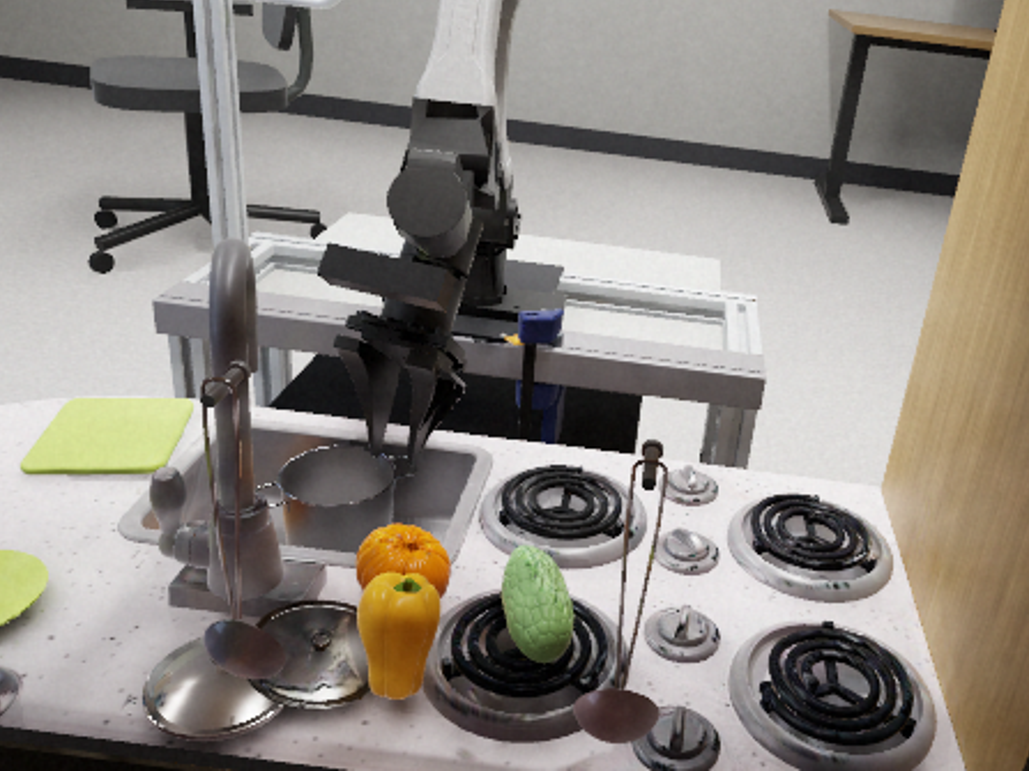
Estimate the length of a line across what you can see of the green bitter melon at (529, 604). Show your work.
Real span ≈ 4.5 cm
Opposite edges: (502, 604), (572, 604)
Apparent span = 572 - 502 = 70 px
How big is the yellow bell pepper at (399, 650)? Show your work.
Real span ≈ 7.2 cm
Opposite edges: (399, 573), (399, 699)
Apparent span = 699 - 573 = 126 px
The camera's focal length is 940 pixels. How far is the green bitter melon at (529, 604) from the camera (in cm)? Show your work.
Distance from the camera = focal length * real span / apparent span = 940 * 4.5 / 70 = 60.4 cm
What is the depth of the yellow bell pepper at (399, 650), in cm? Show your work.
Distance from the camera = focal length * real span / apparent span = 940 * 7.2 / 126 = 53.7 cm
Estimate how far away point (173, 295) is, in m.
1.017
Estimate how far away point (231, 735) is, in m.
0.521
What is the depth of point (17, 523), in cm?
67.4
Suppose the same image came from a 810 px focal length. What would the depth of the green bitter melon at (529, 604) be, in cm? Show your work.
Distance from the camera = focal length * real span / apparent span = 810 * 4.5 / 70 = 52.1 cm
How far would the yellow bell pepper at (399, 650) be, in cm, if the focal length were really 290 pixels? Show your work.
Distance from the camera = focal length * real span / apparent span = 290 * 7.2 / 126 = 16.6 cm
